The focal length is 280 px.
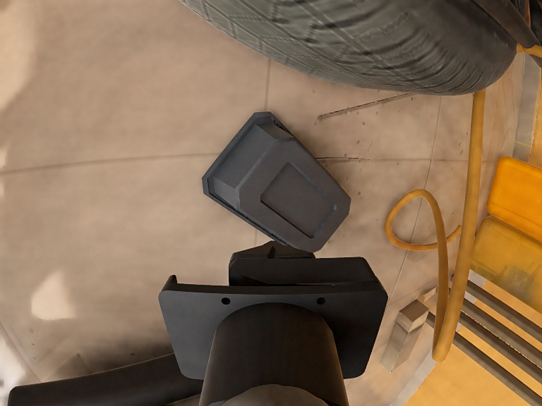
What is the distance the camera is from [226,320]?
11.0 cm

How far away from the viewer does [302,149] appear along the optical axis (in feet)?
0.95

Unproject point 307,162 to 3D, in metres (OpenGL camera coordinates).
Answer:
(0.040, 0.045, -0.300)

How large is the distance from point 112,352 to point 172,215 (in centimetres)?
25.4

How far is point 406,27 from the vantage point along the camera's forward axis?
13.2 cm

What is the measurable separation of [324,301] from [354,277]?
18 millimetres

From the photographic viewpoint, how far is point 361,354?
0.12 m

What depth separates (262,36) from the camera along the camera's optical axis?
0.634 feet

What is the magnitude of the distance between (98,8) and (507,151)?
1263 millimetres

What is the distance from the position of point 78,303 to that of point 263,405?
1.138 feet

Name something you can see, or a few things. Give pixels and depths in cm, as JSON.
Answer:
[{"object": "orange hose", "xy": [441, 350], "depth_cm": 19.4}, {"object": "dark grey plastic tub", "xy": [258, 189], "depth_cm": 28.6}, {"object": "grey-brown slats", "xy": [531, 349], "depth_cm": 47.9}, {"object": "wooden rack", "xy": [408, 323], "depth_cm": 68.8}]

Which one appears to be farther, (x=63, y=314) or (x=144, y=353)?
(x=144, y=353)

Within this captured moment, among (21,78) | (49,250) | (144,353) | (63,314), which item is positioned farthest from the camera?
(144,353)

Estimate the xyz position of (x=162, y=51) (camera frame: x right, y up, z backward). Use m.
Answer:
(-0.111, 0.155, -0.239)

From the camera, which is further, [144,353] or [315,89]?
[144,353]

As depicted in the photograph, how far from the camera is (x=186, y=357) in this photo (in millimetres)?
123

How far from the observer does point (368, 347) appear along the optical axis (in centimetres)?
12.1

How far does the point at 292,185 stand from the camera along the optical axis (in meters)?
0.31
